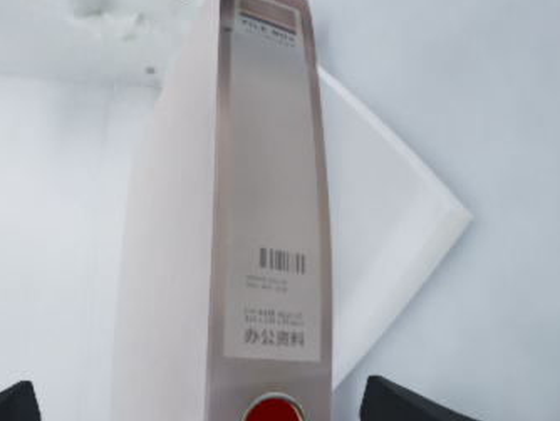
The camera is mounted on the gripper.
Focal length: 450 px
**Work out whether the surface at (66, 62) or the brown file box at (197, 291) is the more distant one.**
the surface at (66, 62)

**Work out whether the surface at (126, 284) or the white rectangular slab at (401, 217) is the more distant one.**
the surface at (126, 284)

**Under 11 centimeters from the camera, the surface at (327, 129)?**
no

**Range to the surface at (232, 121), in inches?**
7.7 inches

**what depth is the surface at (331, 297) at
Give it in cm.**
19.0 centimeters

